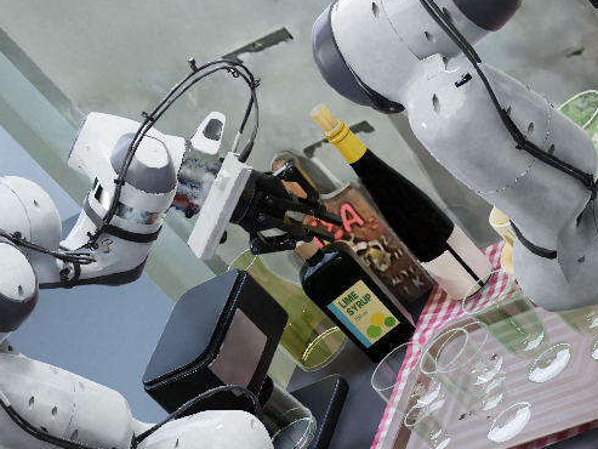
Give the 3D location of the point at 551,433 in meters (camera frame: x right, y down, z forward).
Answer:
(0.305, 0.253, 2.667)

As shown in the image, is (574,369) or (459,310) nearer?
(574,369)

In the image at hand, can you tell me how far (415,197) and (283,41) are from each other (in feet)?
0.918

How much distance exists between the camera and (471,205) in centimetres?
312.9

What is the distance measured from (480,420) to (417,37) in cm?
92.1

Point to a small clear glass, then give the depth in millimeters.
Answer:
(417, 416), 2850 millimeters

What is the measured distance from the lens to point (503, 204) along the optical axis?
2.084 meters

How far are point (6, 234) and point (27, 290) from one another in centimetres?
9.9

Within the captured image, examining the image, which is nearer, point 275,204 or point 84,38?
point 275,204

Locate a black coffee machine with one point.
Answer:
(198,344)

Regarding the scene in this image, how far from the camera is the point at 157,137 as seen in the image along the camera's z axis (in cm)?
273.9

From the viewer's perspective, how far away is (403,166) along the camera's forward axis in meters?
3.118

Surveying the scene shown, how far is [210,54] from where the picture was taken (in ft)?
10.122

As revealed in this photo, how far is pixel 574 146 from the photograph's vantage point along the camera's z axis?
6.802 feet

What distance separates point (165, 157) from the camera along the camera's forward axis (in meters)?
2.672

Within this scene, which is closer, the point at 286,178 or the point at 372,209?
the point at 286,178

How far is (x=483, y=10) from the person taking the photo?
1.994 metres

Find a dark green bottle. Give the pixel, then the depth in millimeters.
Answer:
(330, 278), 3065 millimeters

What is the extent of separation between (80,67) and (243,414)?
2.981 ft

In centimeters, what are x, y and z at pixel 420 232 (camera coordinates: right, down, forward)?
(16.7, 1.1, 303.5)
